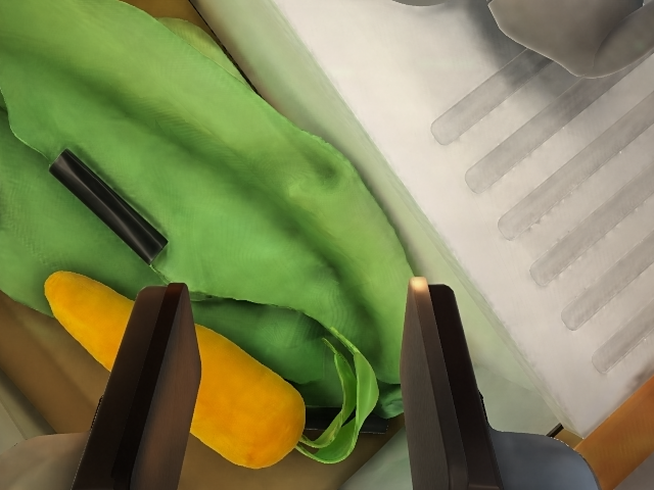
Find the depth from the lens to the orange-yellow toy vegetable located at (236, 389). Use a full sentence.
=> Along the camera's viewing axis, the orange-yellow toy vegetable located at (236, 389) is 22 centimeters out.
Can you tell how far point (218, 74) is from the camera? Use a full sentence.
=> Relative to the camera, point (218, 74) sits at a depth of 23 centimeters.
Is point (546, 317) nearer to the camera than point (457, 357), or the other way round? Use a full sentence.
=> Between point (457, 357) and point (546, 317), the one closer to the camera is point (457, 357).
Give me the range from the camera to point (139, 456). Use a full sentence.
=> The estimated depth of point (139, 456) from the camera is 8 centimeters.
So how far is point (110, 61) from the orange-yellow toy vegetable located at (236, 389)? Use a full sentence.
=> distance from point (110, 61) to the orange-yellow toy vegetable located at (236, 389) is roughly 12 centimeters
